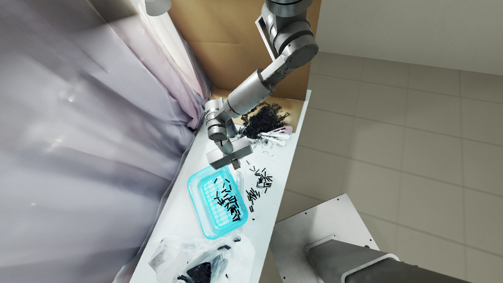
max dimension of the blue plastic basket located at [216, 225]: 0.292 metres.
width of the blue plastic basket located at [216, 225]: 0.202 metres.
